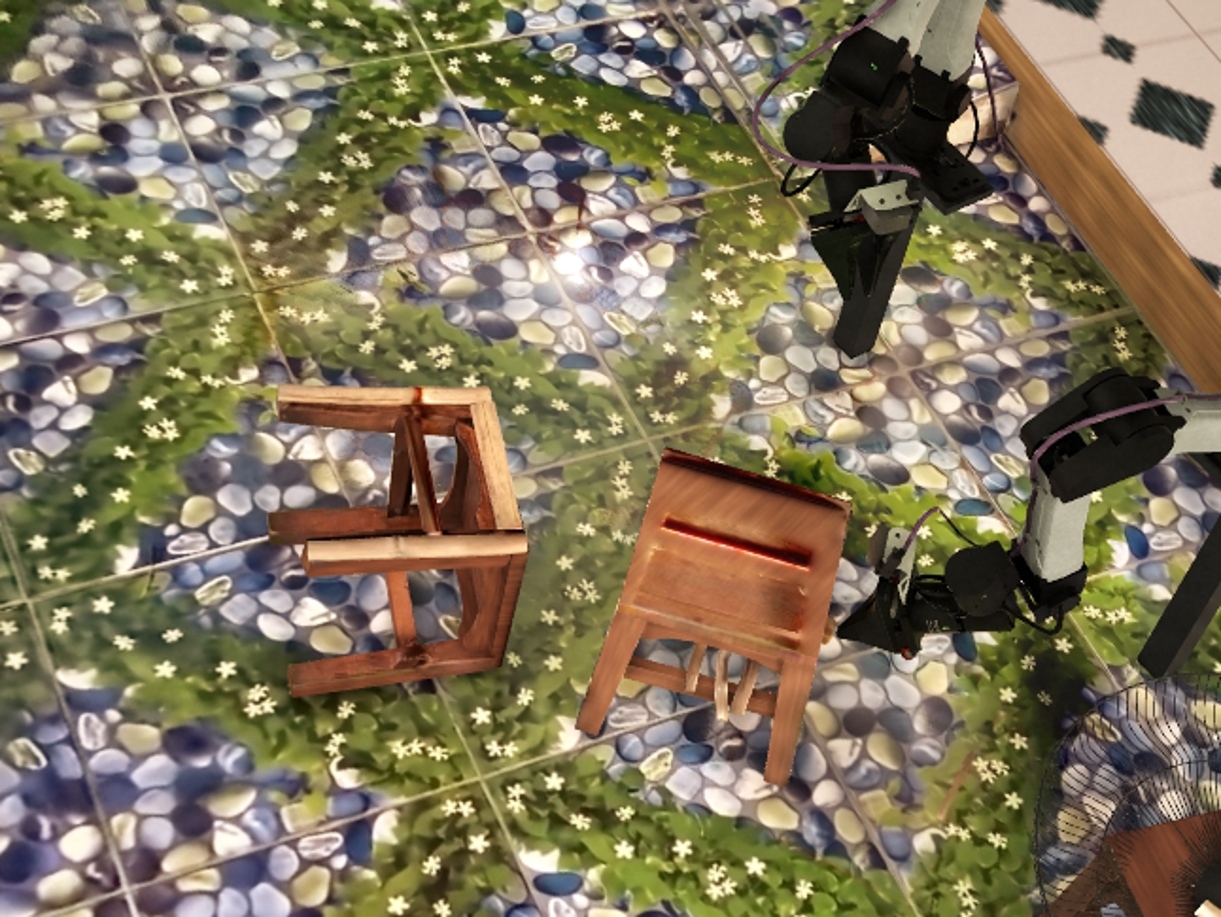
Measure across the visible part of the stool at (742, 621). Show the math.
Actual size ≈ 22.1 cm
Edges: (621, 588), (820, 643)
Apparent size = sqrt((820 - 621)^2 + (643 - 588)^2) = 206 px
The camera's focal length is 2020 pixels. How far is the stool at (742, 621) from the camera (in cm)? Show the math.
Distance from the camera = focal length * actual size / apparent size = 2020 * 22.1 / 206 = 216.7 cm
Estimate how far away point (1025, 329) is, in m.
2.886
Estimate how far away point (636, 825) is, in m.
2.283
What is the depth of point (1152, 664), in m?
2.530
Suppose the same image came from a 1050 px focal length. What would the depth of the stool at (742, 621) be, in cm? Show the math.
Distance from the camera = focal length * actual size / apparent size = 1050 * 22.1 / 206 = 112.6 cm
